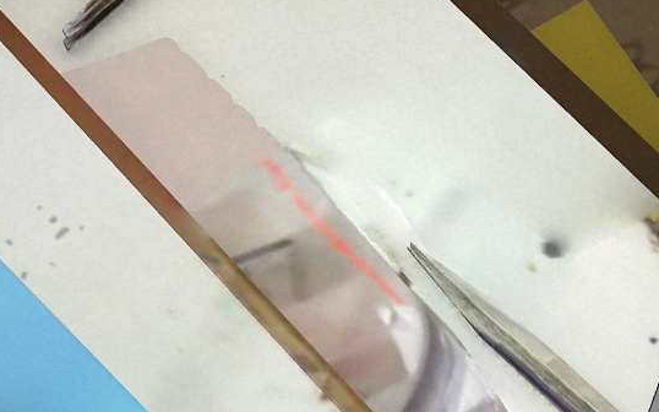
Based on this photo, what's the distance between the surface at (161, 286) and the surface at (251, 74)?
roughly 15.6 cm

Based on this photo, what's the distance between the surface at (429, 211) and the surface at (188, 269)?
roughly 11.8 cm

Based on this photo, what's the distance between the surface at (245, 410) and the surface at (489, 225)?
roughly 15.4 cm

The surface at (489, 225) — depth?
roughly 108.8 cm

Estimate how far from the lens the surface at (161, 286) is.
roughly 99.6 cm

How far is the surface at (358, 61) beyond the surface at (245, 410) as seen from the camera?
roughly 17.7 cm

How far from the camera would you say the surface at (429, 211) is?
roughly 109.2 cm

